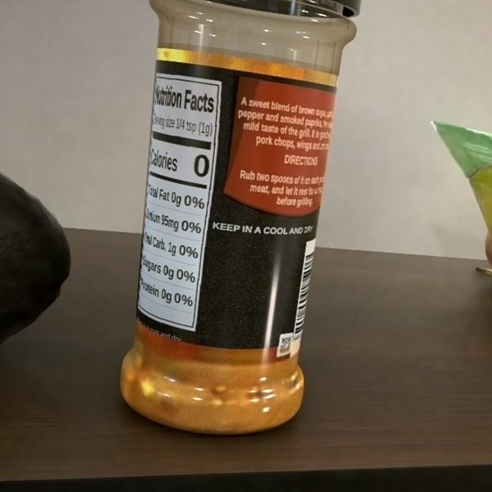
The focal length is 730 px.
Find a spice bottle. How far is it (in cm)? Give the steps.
Pixel: (266, 123)
Endpoints: (143, 207), (317, 220)
Size in the image = √((317 − 143)² + (220 − 207)²) = 174 px
True size ≈ 4.7 cm
Depth = focal length × true size ÷ size in the image = 730 × 4.7 ÷ 174 = 19.7 cm
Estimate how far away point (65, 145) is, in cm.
53.0
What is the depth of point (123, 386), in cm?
21.0
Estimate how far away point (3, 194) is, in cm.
20.9
